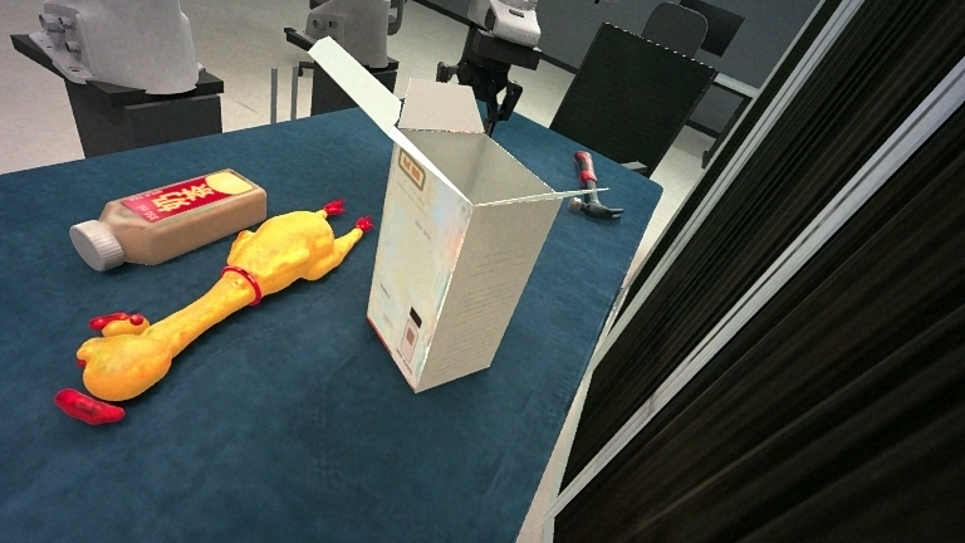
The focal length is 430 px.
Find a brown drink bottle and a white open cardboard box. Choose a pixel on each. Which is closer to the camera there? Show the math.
Brown drink bottle: pixel (194, 214), depth ≈ 41.2 cm
White open cardboard box: pixel (463, 206), depth ≈ 27.2 cm
Depths: 27.2 < 41.2
Closer: white open cardboard box
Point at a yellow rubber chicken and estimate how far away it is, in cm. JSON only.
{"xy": [275, 260], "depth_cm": 39.3}
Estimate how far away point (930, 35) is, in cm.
54.7
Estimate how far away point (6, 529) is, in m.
0.239
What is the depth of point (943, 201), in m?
0.406
